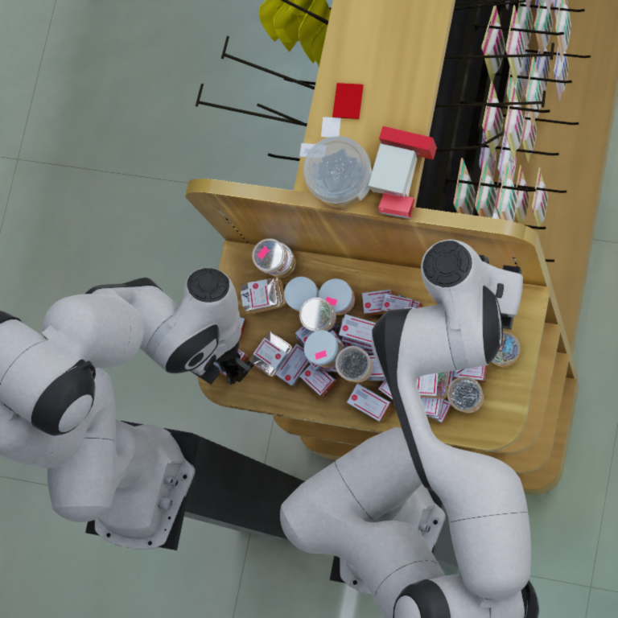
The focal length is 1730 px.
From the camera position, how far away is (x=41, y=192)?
4.340 m

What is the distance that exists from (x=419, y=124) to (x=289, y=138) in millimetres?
1439

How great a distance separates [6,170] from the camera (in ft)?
14.349

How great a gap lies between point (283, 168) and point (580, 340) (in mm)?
840

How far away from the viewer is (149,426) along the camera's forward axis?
3.117m

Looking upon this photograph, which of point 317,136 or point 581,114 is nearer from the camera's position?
point 317,136

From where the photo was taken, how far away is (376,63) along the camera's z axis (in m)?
2.861

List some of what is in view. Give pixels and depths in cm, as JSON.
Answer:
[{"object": "white carton", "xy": [401, 160], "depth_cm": 276.7}, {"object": "staple carton", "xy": [367, 396], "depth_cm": 303.6}]

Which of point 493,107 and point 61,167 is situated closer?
point 493,107

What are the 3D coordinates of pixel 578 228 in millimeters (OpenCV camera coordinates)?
(616, -183, 3941)

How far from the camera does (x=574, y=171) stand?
397.3cm

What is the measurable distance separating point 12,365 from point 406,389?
1.842 feet

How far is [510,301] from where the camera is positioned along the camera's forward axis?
251.5cm

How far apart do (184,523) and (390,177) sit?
60.98 inches

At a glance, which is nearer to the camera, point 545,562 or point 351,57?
point 351,57

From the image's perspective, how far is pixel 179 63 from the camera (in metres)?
4.343

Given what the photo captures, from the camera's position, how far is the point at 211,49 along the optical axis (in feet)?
14.219

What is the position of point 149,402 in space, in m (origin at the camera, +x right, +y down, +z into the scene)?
(-0.384, 0.226, 4.156)
